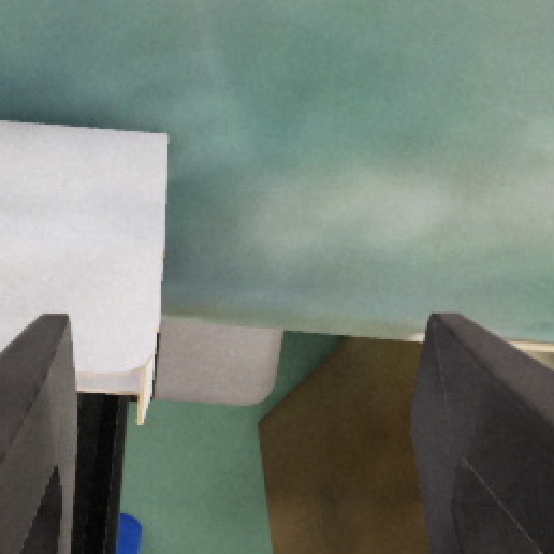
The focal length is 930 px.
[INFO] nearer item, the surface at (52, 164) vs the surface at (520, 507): surface at (520, 507)
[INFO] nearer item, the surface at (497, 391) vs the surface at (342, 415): surface at (497, 391)
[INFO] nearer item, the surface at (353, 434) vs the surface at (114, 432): surface at (114, 432)
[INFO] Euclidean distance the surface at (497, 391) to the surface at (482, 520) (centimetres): 1.6
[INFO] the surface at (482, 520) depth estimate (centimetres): 8.3
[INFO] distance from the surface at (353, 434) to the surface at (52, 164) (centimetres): 93.6
